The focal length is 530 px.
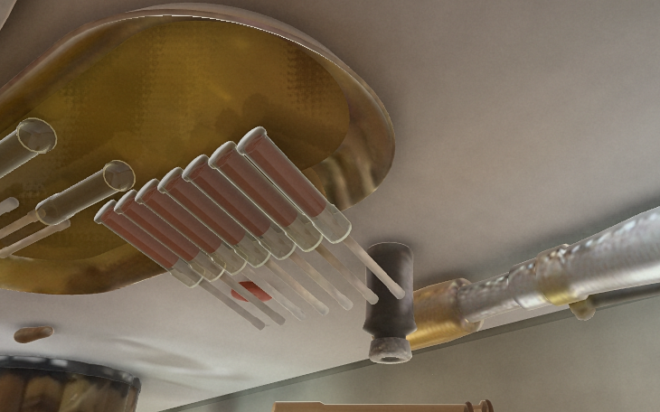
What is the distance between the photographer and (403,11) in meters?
0.118

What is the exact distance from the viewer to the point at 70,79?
0.142m

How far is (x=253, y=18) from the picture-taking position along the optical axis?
110 millimetres

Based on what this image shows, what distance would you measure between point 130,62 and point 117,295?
189 mm

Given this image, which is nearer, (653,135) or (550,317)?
(653,135)

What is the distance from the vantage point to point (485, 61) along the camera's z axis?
0.130 m

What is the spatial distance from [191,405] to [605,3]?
66.0 cm

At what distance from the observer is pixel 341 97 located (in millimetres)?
142

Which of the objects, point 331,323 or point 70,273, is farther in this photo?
point 331,323

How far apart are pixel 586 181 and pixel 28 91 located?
167mm

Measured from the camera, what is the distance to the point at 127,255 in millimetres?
235

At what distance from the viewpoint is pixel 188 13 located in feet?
0.348

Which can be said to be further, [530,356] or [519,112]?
[530,356]

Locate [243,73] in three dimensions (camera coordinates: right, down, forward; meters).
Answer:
(-0.021, -0.033, 0.136)

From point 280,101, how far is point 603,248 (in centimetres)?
13.1

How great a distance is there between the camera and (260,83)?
13.9cm

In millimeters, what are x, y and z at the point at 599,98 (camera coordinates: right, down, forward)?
(73, -29, 138)

